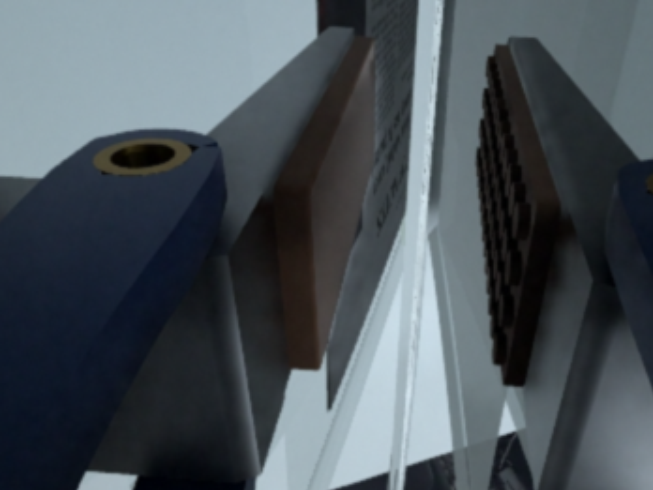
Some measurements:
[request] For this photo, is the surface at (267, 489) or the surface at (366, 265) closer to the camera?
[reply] The surface at (366, 265)
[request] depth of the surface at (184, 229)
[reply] 3.5 cm
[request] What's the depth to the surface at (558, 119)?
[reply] 6.0 cm
